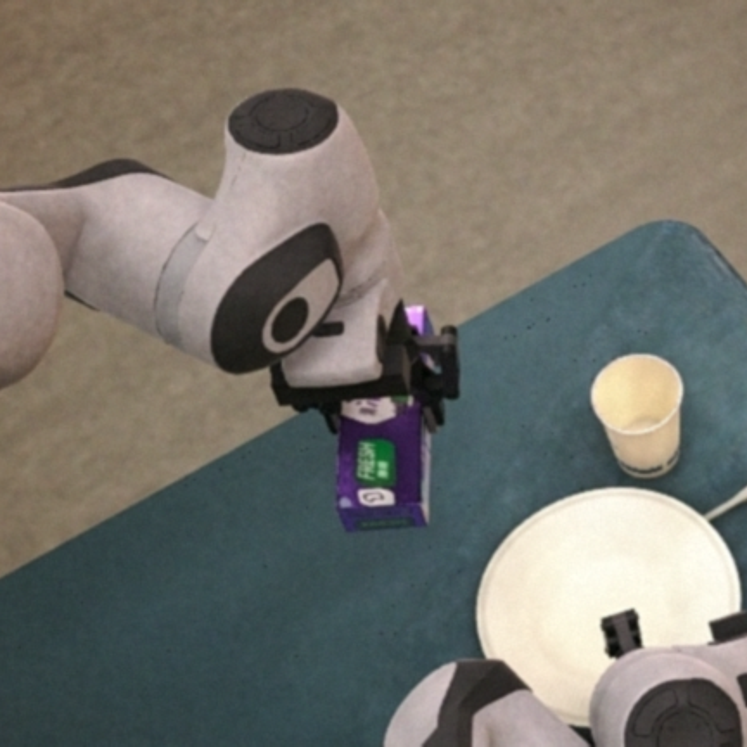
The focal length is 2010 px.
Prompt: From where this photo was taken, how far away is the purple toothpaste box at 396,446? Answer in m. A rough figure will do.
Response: 1.5 m

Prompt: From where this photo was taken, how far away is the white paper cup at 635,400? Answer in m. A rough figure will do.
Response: 1.7 m

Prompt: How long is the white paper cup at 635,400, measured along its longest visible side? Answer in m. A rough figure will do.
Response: 0.1 m

